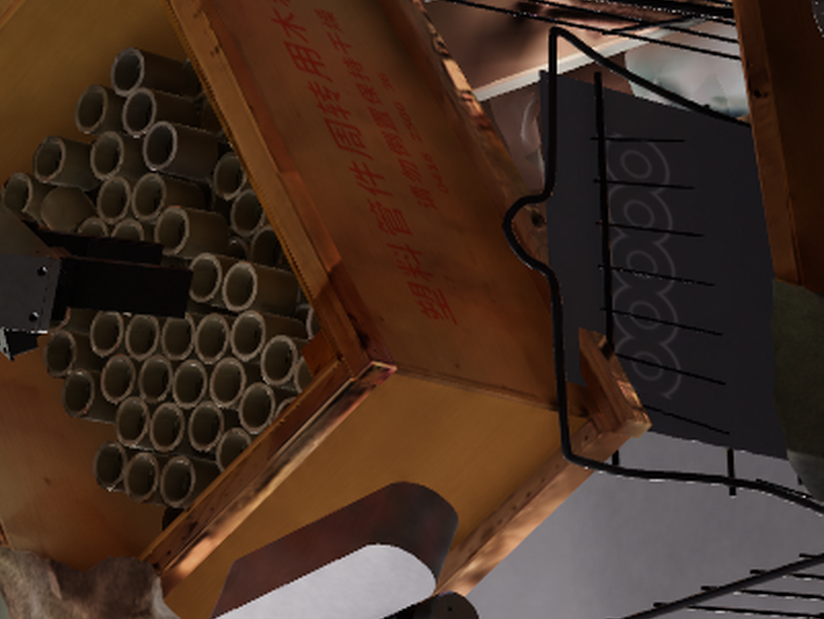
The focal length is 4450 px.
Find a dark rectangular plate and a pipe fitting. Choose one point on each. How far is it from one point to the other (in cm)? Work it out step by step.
Dark rectangular plate: pixel (699, 293), depth ~ 281.9 cm
Pipe fitting: pixel (190, 163), depth ~ 284.3 cm
Gap in the image plane ~ 33.3 cm
Depth gap = 284.3 - 281.9 = 2.4 cm
Straight-line distance = sqrt(gap in the image plane**2 + depth gap**2) = sqrt(33.3**2 + 2.4**2) = 33.4 cm
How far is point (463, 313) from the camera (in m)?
2.687
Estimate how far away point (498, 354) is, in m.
2.680
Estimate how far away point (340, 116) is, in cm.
275.3
